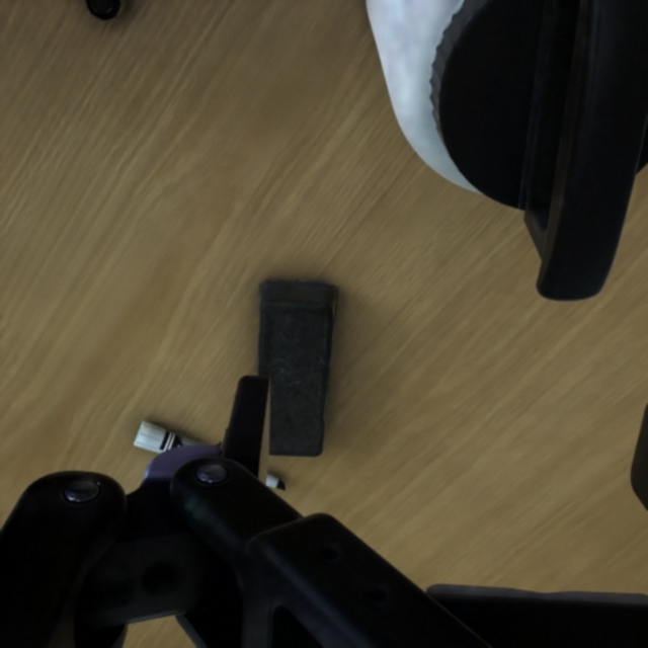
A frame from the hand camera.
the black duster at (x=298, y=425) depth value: 20.9 inches
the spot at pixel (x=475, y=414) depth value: 22.1 inches
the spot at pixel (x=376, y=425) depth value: 22.3 inches
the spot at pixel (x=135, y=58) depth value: 17.2 inches
